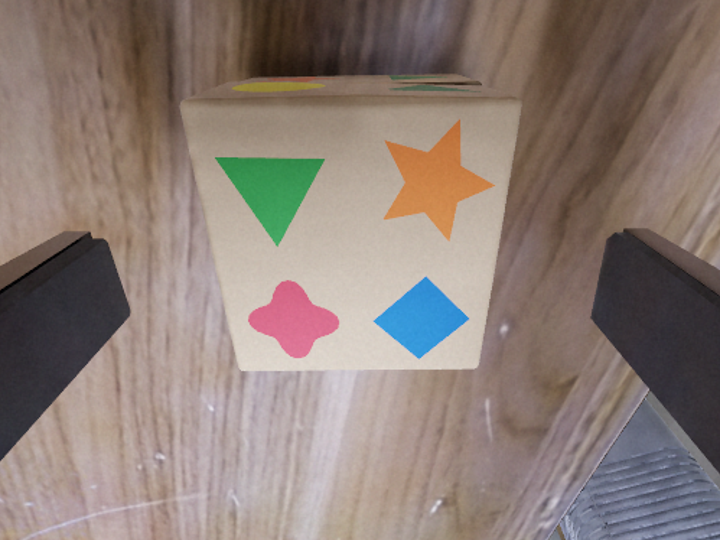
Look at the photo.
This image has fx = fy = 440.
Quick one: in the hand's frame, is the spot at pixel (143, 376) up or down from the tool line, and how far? Go 6 cm down.
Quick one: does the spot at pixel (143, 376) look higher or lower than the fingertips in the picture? The spot at pixel (143, 376) is lower in the picture.
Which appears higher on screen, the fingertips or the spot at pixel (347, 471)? The fingertips are higher in the picture.
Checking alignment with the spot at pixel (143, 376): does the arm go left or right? Looks like left.
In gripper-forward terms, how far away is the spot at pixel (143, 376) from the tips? 5 cm in the pointing direction.
